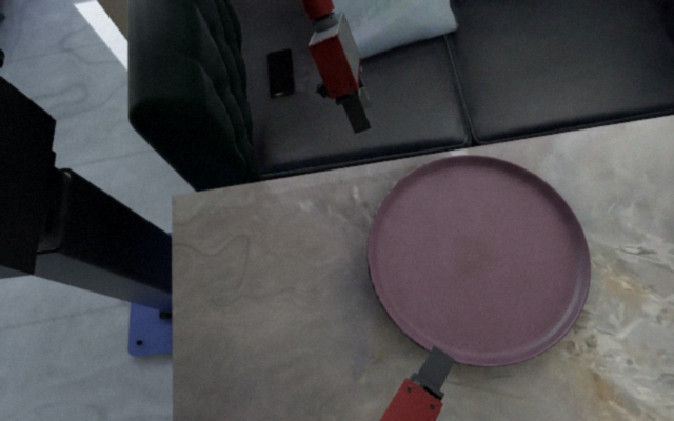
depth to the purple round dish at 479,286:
694 millimeters
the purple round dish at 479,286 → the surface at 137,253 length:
761 millimeters
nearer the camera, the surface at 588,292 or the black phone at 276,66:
the surface at 588,292
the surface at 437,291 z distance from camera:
697 millimeters
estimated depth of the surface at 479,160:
758 millimeters
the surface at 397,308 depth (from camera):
691 millimeters
